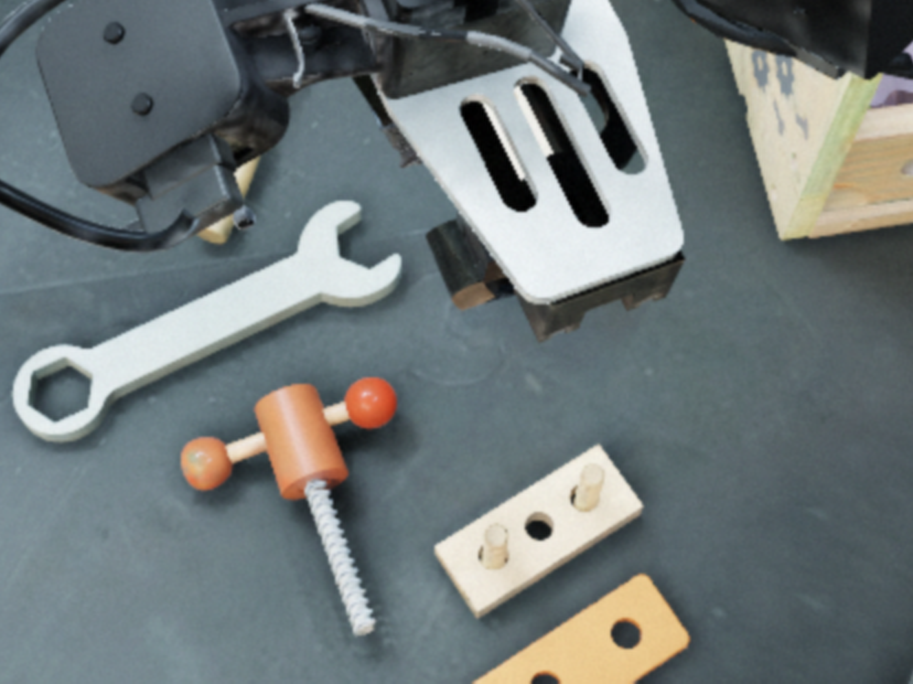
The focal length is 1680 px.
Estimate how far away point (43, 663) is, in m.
0.624
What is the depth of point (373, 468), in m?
0.654
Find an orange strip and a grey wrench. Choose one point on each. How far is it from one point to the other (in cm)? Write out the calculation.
Orange strip: pixel (565, 647), depth: about 61.7 cm
Grey wrench: pixel (195, 336), depth: about 66.8 cm
Gap across the image: about 18.1 cm
Depth gap = 66.8 - 61.7 = 5.1 cm
Total distance = sqrt(gap across the image^2 + depth gap^2) = sqrt(18.1^2 + 5.1^2) = 18.8 cm
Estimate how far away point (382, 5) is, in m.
0.384
